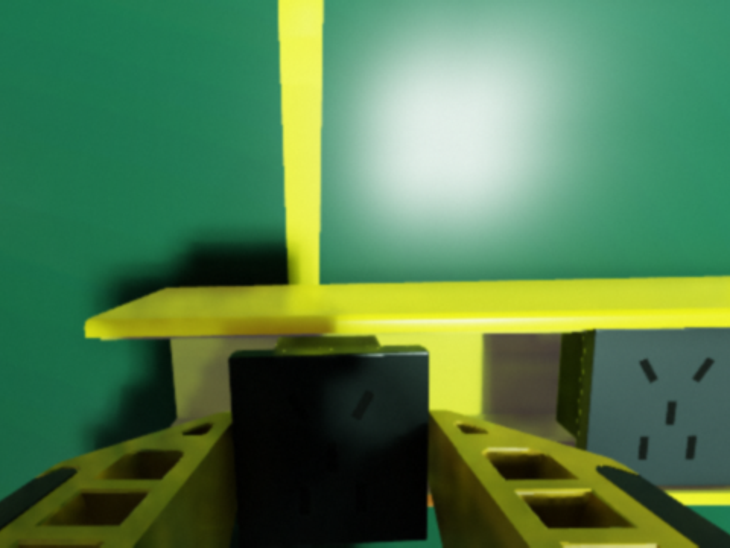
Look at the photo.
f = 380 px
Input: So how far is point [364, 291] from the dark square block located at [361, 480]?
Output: 6.0 cm
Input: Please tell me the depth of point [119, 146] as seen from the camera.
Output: 13.2 cm
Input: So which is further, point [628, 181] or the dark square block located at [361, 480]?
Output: Point [628, 181]
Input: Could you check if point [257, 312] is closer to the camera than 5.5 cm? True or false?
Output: False
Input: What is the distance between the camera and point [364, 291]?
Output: 12.9 cm
